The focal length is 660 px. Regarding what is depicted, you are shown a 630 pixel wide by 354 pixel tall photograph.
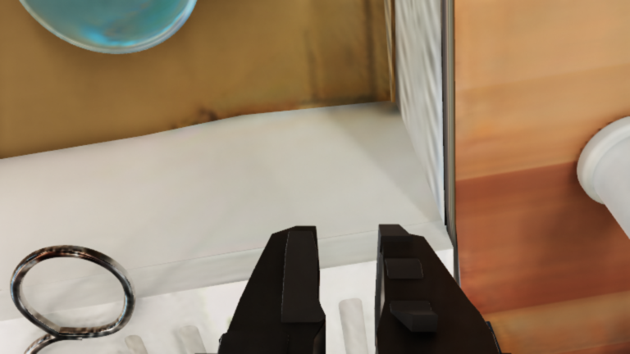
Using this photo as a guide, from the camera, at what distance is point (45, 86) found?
0.884ft

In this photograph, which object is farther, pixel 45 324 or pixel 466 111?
pixel 45 324

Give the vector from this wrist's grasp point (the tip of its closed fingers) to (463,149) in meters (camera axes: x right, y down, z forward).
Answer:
(0.034, -0.030, 0.033)

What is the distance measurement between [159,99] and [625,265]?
18.9 centimetres

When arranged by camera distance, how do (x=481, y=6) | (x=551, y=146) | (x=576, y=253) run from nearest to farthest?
1. (x=481, y=6)
2. (x=551, y=146)
3. (x=576, y=253)

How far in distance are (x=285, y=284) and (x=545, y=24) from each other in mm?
95

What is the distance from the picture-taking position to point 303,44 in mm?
269

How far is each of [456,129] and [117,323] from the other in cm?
11.9

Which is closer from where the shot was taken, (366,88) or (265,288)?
(265,288)

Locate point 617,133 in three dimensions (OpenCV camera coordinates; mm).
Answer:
(82, -12, 180)

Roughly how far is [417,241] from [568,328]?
0.415 ft

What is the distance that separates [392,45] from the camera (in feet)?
0.841

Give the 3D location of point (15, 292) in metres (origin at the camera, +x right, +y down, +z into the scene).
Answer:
(-0.088, 0.034, 0.196)

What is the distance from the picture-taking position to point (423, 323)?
112mm

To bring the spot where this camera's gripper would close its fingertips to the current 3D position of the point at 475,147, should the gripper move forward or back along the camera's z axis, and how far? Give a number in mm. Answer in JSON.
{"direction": "forward", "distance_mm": 33}

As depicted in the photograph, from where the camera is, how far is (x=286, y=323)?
0.381 feet

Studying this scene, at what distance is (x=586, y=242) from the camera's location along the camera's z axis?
212 mm

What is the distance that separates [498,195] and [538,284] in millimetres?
44

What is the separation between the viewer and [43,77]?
26.7cm

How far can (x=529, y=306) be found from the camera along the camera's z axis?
0.227m

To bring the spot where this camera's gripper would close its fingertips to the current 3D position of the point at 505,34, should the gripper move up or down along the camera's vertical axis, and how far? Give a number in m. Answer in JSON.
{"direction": "up", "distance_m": 0.058}

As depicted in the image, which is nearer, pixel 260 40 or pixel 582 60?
pixel 582 60

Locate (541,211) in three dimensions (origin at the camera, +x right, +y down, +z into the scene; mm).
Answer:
(69, 11, 202)

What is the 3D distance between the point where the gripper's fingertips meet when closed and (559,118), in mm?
78

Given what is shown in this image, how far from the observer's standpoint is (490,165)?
190 millimetres

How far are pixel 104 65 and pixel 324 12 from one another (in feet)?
0.298

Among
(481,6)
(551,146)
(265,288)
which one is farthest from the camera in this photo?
(551,146)
